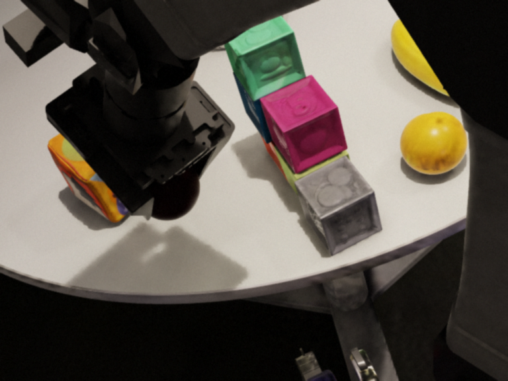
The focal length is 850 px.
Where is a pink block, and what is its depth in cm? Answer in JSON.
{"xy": [301, 118], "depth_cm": 75.0}
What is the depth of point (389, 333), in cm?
155.4
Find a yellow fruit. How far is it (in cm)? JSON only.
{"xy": [424, 134], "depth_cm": 77.4}
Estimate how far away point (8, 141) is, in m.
1.008
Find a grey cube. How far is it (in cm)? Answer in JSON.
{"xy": [333, 189], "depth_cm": 75.2}
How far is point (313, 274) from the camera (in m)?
0.763
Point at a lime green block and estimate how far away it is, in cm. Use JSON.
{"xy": [287, 168], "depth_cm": 82.5}
